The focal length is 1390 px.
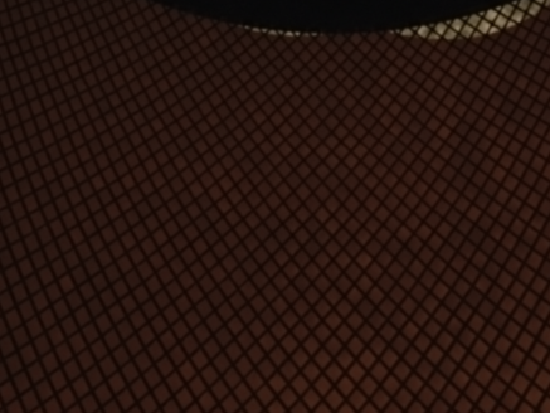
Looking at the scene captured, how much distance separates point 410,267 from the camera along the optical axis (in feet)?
0.836

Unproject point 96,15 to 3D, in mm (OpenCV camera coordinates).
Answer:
(-37, -39, 282)

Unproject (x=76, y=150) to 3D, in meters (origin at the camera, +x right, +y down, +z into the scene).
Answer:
(-0.037, -0.010, 0.256)

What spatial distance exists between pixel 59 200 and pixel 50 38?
1.53 inches

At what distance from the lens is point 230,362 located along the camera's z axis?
239 mm

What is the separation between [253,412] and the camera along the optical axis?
9.25 inches

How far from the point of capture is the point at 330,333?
24.7 centimetres

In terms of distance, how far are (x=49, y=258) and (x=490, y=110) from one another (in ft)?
0.305

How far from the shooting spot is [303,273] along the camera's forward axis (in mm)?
253

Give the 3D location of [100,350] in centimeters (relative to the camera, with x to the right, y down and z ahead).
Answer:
(-3.0, 2.4, 23.4)

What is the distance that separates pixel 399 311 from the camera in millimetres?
249

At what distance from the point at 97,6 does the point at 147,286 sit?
68 millimetres

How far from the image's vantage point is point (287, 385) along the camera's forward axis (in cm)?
23.7

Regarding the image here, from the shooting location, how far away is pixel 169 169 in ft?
0.871

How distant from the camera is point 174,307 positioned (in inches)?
9.62

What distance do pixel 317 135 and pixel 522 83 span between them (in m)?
0.042

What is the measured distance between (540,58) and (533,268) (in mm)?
51
